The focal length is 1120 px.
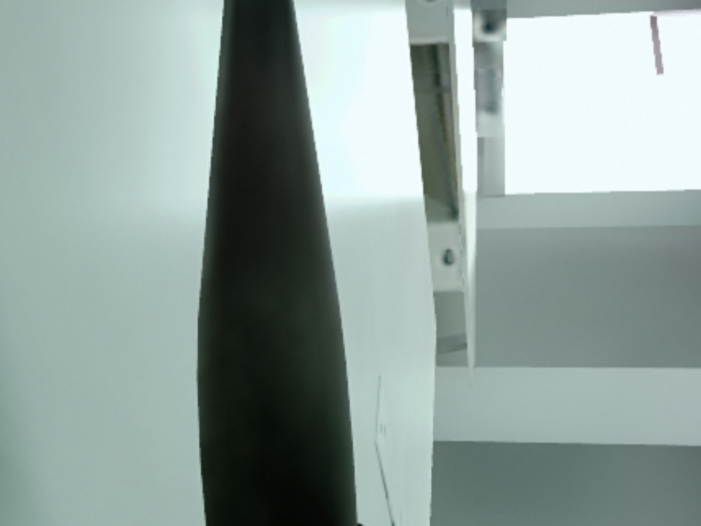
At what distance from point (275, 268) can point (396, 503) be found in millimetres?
1166

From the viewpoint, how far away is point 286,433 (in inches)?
2.50

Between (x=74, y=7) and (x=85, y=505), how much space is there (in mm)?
141

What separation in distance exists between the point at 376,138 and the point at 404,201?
30.7 cm

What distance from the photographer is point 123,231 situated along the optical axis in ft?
1.149

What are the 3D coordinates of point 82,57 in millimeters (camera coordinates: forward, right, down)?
(317, -77, -59)

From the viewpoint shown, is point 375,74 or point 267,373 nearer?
point 267,373

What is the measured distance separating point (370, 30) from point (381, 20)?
0.106 metres

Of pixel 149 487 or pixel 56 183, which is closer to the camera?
pixel 56 183

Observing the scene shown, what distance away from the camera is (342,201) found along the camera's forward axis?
2.755ft

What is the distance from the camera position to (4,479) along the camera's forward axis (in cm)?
26.3

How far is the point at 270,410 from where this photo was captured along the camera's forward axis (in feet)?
0.209

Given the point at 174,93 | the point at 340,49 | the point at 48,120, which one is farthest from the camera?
the point at 340,49

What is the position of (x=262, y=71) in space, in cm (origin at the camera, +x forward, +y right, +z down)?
(11.1, -0.9, -1.9)

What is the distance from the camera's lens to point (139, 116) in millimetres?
368

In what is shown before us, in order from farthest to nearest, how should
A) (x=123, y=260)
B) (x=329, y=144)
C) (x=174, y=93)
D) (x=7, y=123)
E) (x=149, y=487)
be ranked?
(x=329, y=144) → (x=174, y=93) → (x=149, y=487) → (x=123, y=260) → (x=7, y=123)

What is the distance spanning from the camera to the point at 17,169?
10.73 inches

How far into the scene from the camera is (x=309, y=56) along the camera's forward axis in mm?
702

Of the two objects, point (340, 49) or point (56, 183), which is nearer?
point (56, 183)

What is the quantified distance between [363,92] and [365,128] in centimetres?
3.2

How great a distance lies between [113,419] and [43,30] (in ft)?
0.393

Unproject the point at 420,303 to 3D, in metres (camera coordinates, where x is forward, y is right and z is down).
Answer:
(1.635, 0.102, 0.058)

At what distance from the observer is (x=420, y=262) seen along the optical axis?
1.644 m
